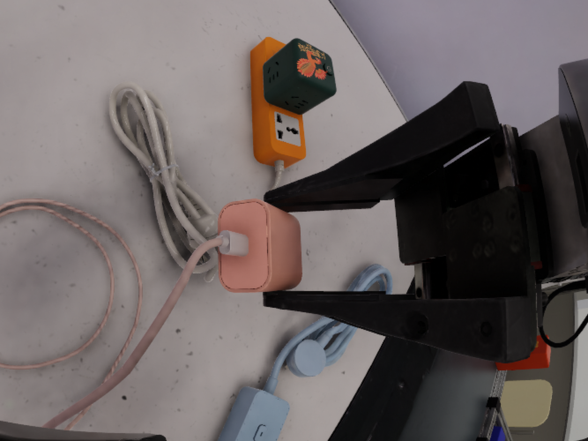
[request] How far does the hand have to reach forward to get level with the orange power strip at 283,138 (centimetres)? Tell me briefly.
[reply] 30.0 cm.
[request] If the end effector should aim straight at the orange power strip at 283,138, what in-plane move is needed (centimetres)? Answer in a sentence.
[reply] The offset is 0.4 cm to the right and 9.1 cm up.
[request] Work out whether, in its camera frame, the gripper shifts up or down to point straight at the pink plug at 253,267. Tell me briefly.
[reply] Up, in the camera frame.
[request] the light blue power strip at 251,411 or the dark green plug adapter closer to fingers
Answer in a sentence.
[reply] I'd say the light blue power strip.
[request] What distance lies between pixel 504,280 and the tips of the gripper (centimetres)? Answer in a sentence.
[reply] Distance is 9.9 cm.
[request] what in-plane offset gets the end effector aligned with pixel 581,231 in the wrist cam view
Measure in centimetres. Answer in a sentence.
[reply] Move 10.8 cm to the right and 5.1 cm up to align with pixel 581,231.
